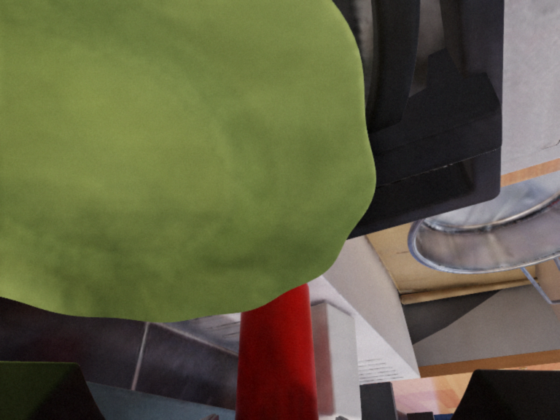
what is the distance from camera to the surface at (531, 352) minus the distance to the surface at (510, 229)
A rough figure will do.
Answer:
14 cm.
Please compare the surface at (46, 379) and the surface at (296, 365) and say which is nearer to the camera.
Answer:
The surface at (46, 379).
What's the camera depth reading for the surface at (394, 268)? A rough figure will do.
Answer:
38 cm.
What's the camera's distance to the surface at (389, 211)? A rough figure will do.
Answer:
9 cm.
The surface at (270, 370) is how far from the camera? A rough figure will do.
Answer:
13 cm.
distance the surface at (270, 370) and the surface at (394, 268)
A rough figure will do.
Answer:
28 cm.
